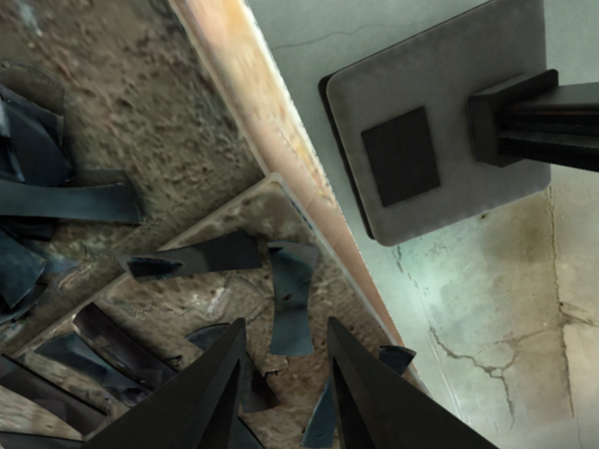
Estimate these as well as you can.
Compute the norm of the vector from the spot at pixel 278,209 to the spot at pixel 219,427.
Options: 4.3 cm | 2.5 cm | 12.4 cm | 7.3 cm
7.3 cm
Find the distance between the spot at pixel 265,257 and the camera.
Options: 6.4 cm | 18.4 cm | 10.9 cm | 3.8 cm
10.9 cm
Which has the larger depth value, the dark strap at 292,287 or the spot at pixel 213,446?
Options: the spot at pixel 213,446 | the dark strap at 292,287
the dark strap at 292,287
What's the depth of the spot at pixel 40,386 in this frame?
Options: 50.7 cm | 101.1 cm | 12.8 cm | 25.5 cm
12.8 cm
